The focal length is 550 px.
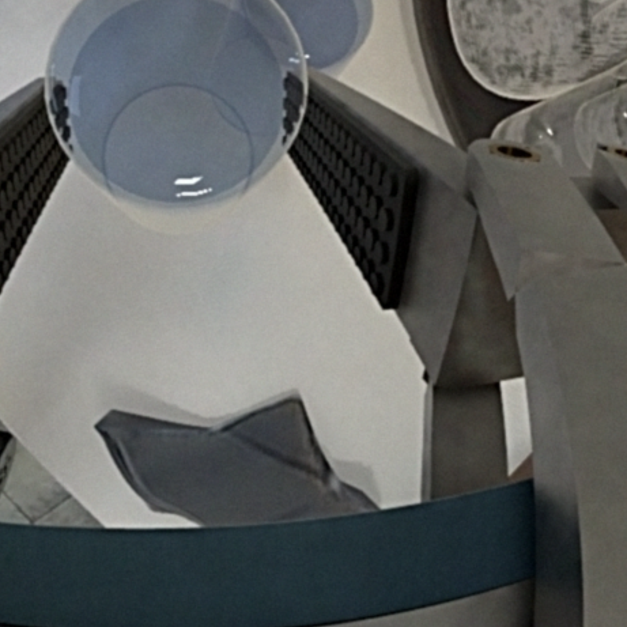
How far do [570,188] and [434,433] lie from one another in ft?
0.09

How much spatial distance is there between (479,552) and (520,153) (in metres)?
0.05

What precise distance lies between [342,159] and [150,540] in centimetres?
7.3

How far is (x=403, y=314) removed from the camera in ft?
0.24

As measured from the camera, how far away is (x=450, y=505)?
24 millimetres

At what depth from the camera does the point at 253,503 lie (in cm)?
29.8

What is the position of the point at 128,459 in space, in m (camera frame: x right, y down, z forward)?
(-0.093, 0.079, 0.271)

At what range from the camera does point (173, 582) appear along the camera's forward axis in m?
0.02

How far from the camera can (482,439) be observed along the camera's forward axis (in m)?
0.06

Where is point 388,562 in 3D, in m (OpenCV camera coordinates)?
(0.004, 0.010, 0.022)

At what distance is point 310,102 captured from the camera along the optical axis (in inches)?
3.95

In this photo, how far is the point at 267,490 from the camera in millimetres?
300

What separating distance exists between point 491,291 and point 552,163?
0.048 ft

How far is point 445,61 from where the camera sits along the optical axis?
31.7cm

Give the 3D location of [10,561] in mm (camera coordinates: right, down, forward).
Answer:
(-11, 11, 19)

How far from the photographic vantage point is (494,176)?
1.86 inches
